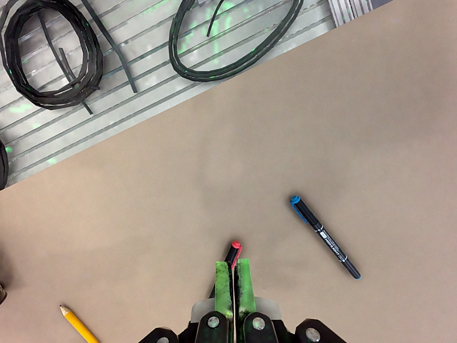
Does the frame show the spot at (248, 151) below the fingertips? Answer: No
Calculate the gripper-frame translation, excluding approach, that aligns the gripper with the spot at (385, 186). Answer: Right: 18 centimeters, up: 2 centimeters
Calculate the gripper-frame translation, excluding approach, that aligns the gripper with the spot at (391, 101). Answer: Right: 17 centimeters, up: 12 centimeters
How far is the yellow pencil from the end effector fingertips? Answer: 28 centimeters
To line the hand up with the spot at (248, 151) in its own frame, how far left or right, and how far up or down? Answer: Right: 2 centimeters, up: 6 centimeters
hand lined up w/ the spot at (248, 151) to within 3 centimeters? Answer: No
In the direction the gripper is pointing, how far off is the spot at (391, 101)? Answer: 11 centimeters
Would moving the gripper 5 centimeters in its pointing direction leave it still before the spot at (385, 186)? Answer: Yes
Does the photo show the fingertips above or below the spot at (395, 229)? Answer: Below
